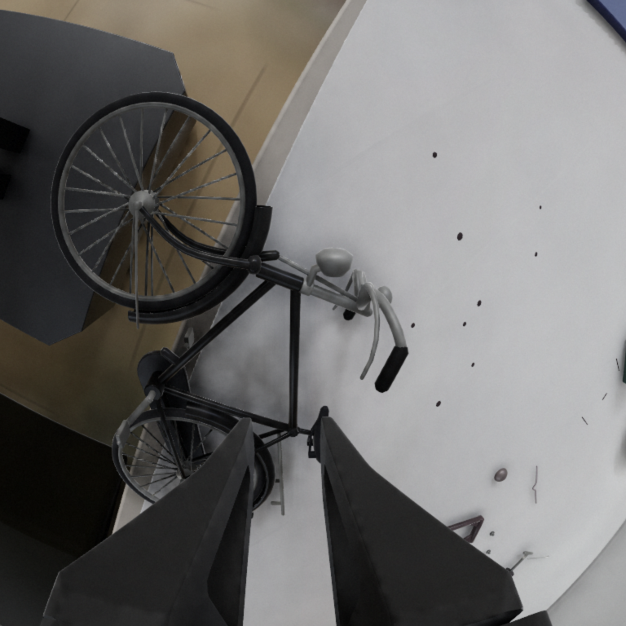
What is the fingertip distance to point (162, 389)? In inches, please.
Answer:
1.8 inches.
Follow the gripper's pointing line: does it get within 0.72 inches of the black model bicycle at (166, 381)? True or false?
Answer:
False.
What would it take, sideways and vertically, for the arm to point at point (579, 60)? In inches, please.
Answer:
7.0 inches to the right, 6.4 inches up.
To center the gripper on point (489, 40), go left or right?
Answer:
Right.
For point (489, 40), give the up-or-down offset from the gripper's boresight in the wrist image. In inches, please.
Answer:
5.8 inches up.
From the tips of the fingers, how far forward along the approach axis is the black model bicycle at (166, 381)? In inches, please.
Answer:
0.7 inches.
